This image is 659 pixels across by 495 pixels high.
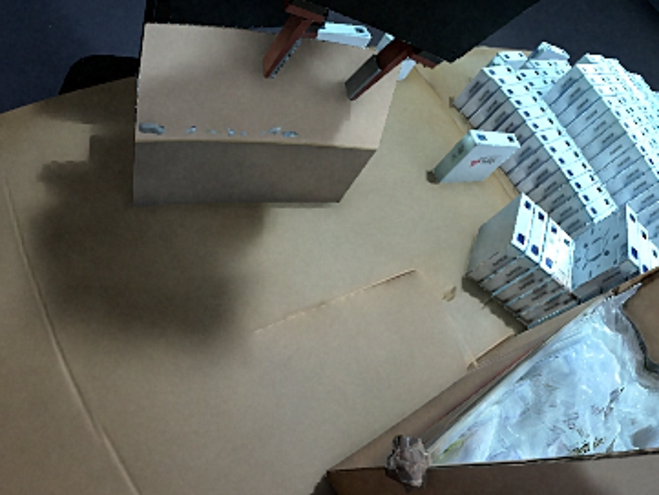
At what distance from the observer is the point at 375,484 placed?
0.281m

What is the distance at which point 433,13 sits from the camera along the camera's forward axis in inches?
10.45

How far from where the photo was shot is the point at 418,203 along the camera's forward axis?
21.44 inches

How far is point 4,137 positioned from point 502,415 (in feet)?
1.723

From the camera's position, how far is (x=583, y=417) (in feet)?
0.852

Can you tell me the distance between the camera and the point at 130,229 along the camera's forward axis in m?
0.395

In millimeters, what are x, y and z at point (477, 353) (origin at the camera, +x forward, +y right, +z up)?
(470, 162, -115)

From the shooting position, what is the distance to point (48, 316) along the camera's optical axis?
331 mm

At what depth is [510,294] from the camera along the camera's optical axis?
50.0 centimetres

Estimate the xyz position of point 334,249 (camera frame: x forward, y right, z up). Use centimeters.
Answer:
(46.7, 0.6, -0.2)

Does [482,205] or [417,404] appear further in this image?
[482,205]

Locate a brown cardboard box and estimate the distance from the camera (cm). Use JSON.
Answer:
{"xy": [179, 73], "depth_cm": 31.7}

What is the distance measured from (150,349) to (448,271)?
332 millimetres

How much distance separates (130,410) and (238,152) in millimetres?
228

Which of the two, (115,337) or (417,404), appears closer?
(115,337)

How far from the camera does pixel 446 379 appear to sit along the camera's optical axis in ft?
1.445

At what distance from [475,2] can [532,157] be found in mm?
396
